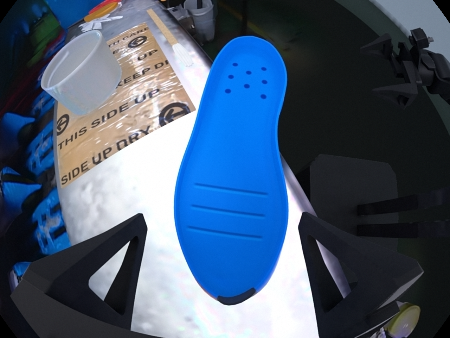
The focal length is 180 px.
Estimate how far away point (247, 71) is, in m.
0.162
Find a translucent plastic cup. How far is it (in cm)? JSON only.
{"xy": [72, 84], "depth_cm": 12.7}
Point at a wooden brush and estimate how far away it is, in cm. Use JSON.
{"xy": [181, 56], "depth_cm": 19.0}
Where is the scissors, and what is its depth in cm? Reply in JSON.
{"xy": [95, 12], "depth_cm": 24.6}
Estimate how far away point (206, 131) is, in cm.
14.9
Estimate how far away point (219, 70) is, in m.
0.160
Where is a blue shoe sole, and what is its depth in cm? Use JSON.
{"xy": [245, 242], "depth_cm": 13.2}
